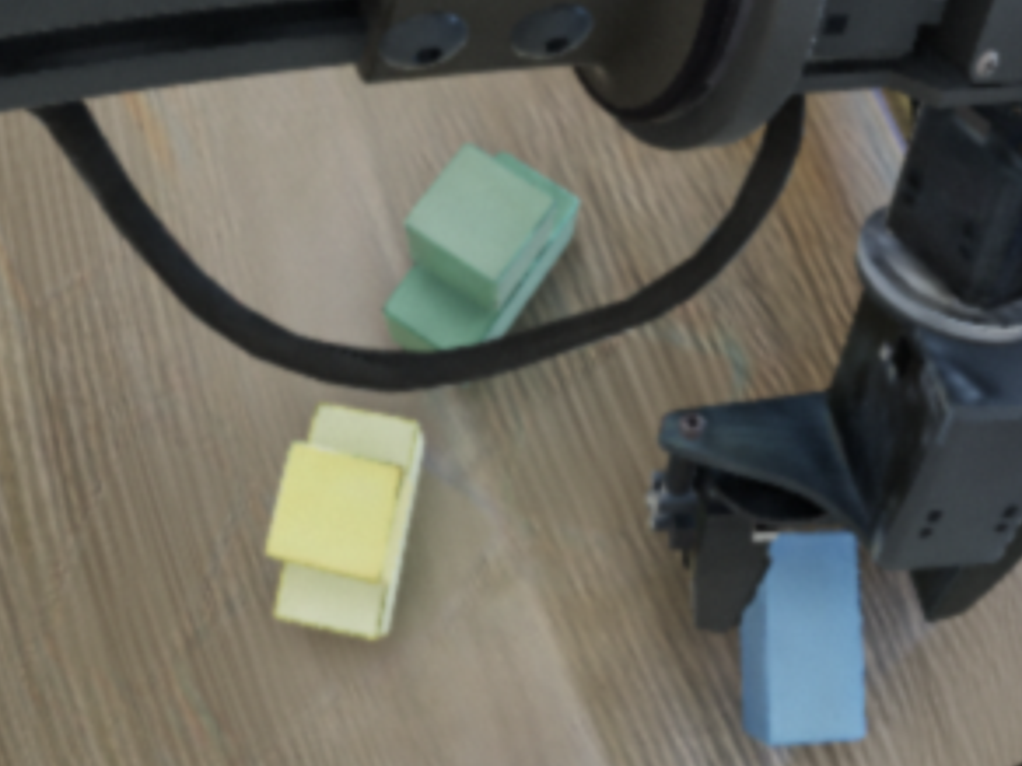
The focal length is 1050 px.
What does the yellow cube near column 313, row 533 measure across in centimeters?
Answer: around 3.1 centimeters
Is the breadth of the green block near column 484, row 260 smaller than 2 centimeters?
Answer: no
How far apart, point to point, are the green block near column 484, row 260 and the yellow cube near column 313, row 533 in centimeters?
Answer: around 8.1 centimeters
